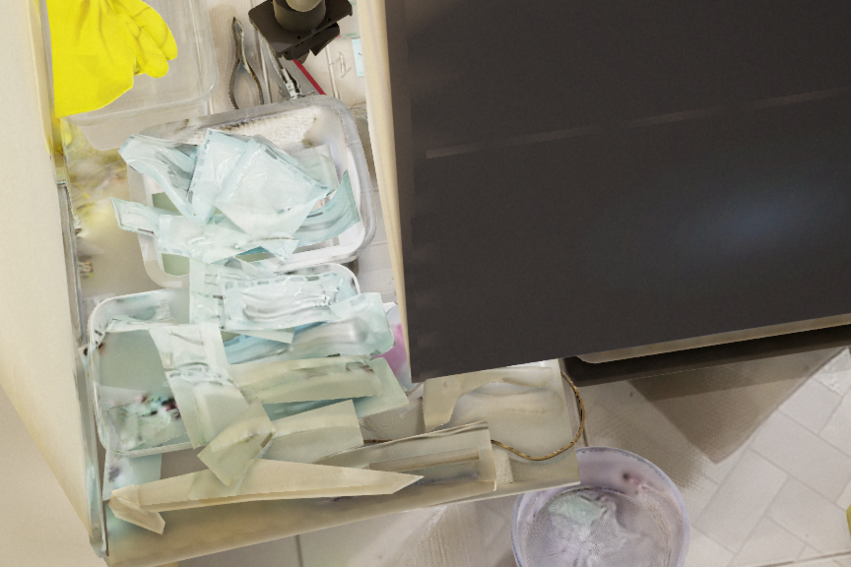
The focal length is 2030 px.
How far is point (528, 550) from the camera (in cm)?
294.5
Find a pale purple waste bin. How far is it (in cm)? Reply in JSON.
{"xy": [665, 504], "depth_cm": 292.2}
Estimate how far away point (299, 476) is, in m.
2.049
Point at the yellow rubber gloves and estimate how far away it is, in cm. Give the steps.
Position in the image: (127, 43)
Endpoints: (52, 59), (177, 49)
Apparent size = sqrt((177 - 52)**2 + (59 - 49)**2) = 125 px
Real size ~ 13.6 cm
Distance from the camera = focal length * real size / apparent size = 2030 * 13.6 / 125 = 220.9 cm
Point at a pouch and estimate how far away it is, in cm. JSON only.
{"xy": [314, 232], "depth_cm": 225.2}
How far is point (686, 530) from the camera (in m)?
2.844
